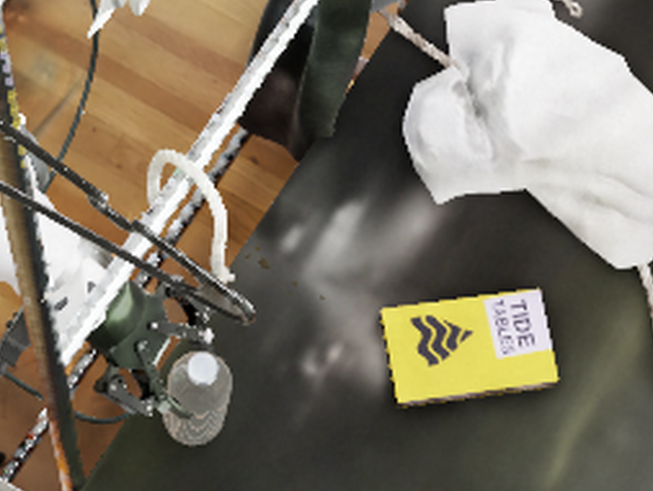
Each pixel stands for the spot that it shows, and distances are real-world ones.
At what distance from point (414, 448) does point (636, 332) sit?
0.278m

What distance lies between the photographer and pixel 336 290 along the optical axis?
102.07 inches

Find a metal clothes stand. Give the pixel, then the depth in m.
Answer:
(3, 474), 2.851 m

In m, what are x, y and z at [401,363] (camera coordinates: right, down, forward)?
(0.080, 0.125, 2.547)

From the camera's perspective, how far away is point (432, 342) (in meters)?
2.556

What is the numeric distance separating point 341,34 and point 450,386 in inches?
15.58

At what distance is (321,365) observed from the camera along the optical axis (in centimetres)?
256.4

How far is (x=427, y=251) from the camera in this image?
2.612m

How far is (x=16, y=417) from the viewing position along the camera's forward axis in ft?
9.819

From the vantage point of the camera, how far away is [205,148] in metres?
2.190

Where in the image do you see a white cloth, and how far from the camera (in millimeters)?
[522, 112], 2618 millimeters

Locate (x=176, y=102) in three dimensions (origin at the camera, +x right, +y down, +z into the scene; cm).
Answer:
(-19.7, -18.8, 314.5)

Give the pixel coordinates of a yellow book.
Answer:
[432,360]

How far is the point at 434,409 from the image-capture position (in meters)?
2.554

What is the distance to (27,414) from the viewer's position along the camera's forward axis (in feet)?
9.825
